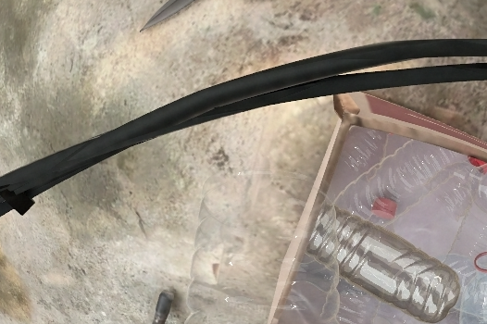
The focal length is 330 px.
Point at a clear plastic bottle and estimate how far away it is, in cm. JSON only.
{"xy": [408, 270], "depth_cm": 27.0}
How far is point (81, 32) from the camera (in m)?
0.381
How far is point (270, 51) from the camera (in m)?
0.351
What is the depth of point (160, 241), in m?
0.511
